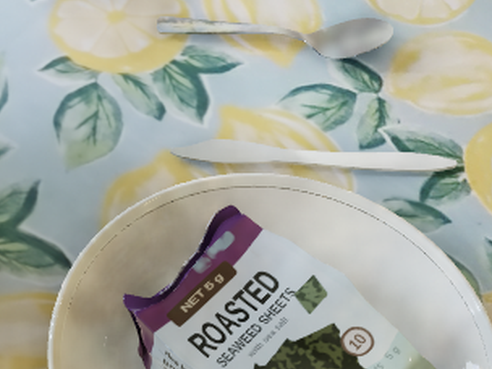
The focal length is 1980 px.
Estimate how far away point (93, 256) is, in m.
0.96
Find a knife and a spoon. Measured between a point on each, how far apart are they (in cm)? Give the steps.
Knife: at (377, 159), depth ≈ 106.2 cm
Spoon: at (339, 46), depth ≈ 111.7 cm
Gap in the image plane ≈ 6.0 cm
Depth gap = 111.7 - 106.2 = 5.5 cm
Distance = √(gap in the image plane² + depth gap²) = √(6.0² + 5.5²) = 8.1 cm
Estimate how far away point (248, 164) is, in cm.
105.1
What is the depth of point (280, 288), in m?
0.94
